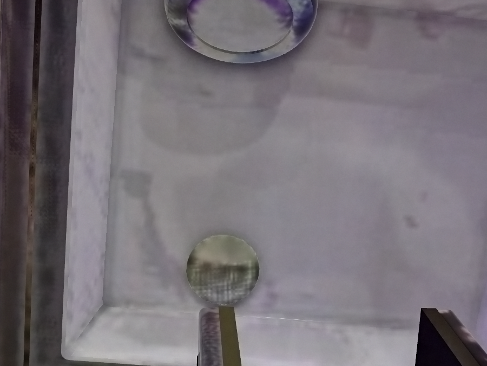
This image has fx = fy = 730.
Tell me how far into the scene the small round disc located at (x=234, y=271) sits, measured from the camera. 20.9cm.
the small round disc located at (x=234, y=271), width 2.1cm.
